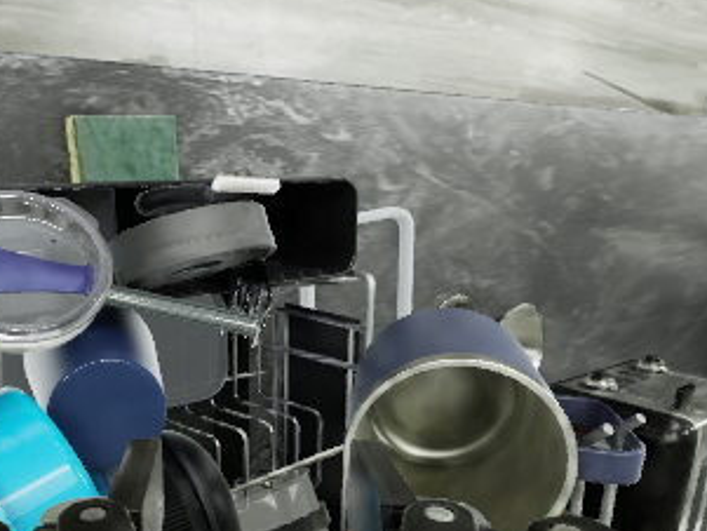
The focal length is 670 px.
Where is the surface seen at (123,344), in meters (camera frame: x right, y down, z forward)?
(-0.119, 0.040, 0.321)

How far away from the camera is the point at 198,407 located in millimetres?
536

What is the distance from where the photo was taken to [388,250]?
2.303 feet

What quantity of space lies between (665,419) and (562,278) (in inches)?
8.43

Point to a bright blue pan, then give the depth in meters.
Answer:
(8, 478), 0.242 meters

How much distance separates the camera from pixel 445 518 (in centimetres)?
10.8

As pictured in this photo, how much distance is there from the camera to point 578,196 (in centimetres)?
94.4

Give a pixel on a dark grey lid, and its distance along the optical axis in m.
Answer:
(200, 229), 0.297 m

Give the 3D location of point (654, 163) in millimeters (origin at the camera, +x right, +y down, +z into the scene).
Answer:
(402, -127, 1073)

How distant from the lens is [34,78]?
17.07 inches

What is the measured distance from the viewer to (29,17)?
1.236m

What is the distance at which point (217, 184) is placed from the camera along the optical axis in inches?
12.08

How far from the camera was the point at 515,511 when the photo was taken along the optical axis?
29.3 centimetres
